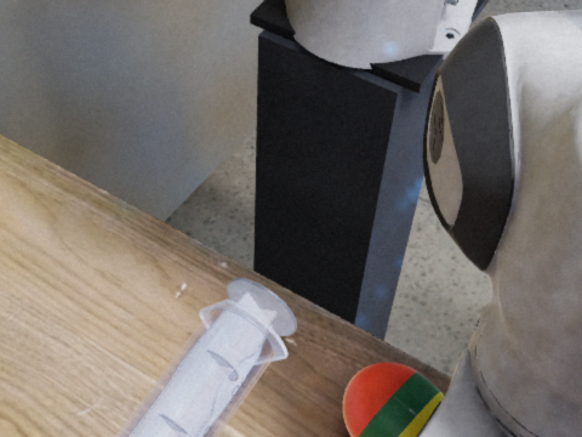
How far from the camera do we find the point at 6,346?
0.571m

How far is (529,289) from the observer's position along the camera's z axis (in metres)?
0.311

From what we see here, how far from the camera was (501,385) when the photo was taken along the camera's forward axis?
35.3 cm

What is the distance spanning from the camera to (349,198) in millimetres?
874

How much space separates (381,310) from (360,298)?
0.540 feet

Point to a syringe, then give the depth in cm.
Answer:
(201,375), 50.2 cm

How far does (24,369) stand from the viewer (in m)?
0.560

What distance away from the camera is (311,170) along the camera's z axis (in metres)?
0.877

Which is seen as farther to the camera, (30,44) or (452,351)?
(452,351)

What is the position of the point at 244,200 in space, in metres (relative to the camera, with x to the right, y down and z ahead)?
(-0.096, -0.036, 1.799)

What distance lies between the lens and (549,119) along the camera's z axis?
0.311 m

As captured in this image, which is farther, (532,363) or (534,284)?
(532,363)

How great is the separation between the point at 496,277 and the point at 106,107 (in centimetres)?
112.4

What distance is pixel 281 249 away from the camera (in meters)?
1.001

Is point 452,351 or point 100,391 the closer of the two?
point 100,391

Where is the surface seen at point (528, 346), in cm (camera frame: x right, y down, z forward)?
(8.7, 4.7, 32.2)

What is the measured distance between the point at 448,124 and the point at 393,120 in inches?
16.36

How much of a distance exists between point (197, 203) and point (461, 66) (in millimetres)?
1453
